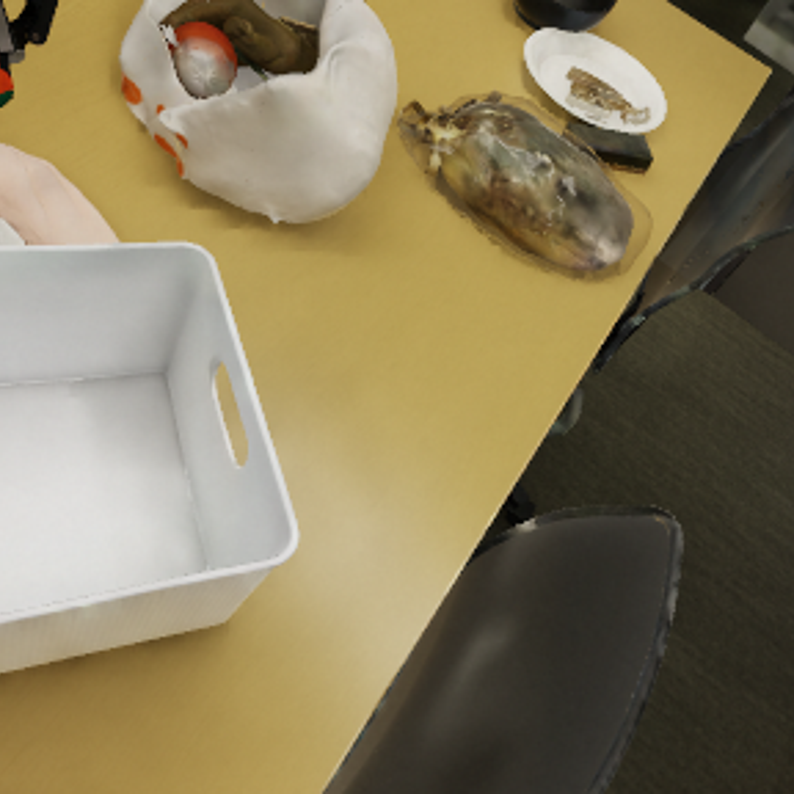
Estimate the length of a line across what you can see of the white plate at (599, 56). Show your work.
Real size ≈ 23.2 cm
Edges: (524, 45), (664, 115)
Apparent size = √((664 - 524)² + (115 - 45)²) = 157 px
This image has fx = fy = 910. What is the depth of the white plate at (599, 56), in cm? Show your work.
Distance from the camera = focal length · real size / apparent size = 910 · 23.2 / 157 = 134.5 cm
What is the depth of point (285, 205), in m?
0.960
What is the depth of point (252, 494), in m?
0.661
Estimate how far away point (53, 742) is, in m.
0.637
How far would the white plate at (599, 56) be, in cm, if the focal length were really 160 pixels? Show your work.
Distance from the camera = focal length · real size / apparent size = 160 · 23.2 / 157 = 23.6 cm
